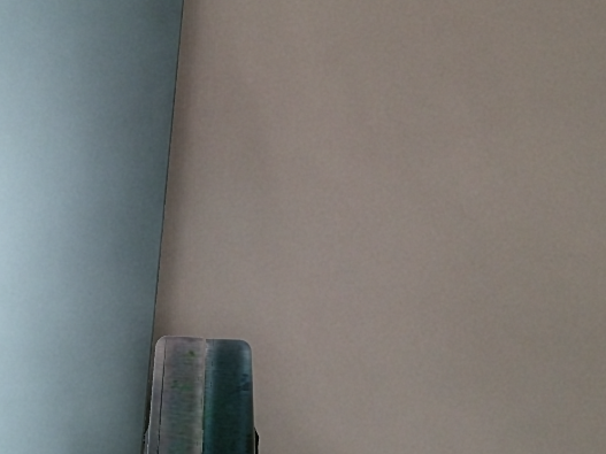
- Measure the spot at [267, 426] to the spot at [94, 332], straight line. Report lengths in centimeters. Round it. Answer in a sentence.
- The real-world distance between the spot at [267, 426] and the spot at [94, 332] is approximately 5 centimetres.
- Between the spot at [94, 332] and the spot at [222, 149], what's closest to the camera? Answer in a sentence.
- Of the spot at [94, 332] and the spot at [222, 149], nearest the camera position is the spot at [94, 332].
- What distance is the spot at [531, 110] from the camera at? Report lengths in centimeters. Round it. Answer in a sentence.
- From the lens, the spot at [531, 110] is about 22 centimetres away.
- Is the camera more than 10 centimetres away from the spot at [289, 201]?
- yes
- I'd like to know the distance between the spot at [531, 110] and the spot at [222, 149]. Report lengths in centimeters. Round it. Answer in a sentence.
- Measured point to point, the spot at [531, 110] and the spot at [222, 149] are 8 centimetres apart.
